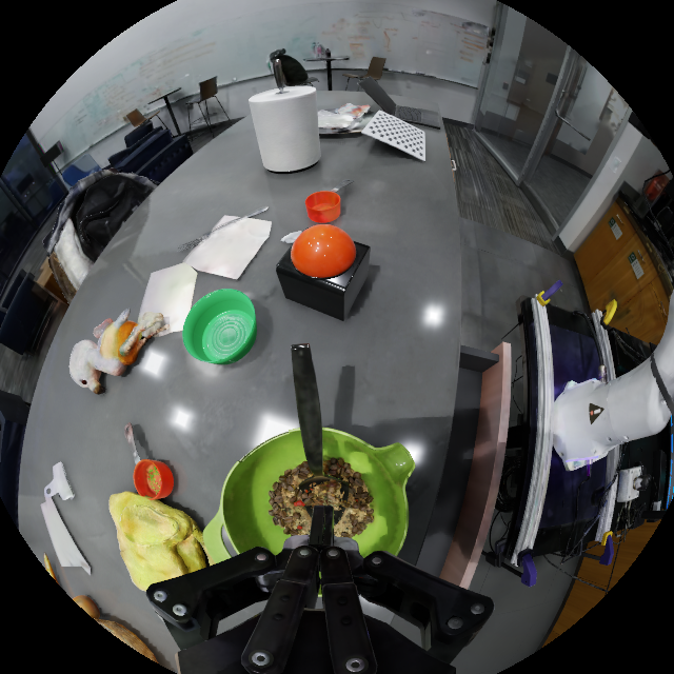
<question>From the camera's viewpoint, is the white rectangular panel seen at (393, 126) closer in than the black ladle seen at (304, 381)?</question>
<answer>No</answer>
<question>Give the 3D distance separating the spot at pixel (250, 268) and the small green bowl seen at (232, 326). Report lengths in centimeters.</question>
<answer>12.3 cm</answer>
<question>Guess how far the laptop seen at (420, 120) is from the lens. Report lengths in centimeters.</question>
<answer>76.5 cm</answer>
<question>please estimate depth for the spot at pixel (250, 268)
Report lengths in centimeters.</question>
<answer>44.1 cm</answer>
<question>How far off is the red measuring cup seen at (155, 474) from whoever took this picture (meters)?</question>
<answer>0.284 m</answer>
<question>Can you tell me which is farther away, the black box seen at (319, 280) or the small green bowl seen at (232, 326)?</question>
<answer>The small green bowl</answer>
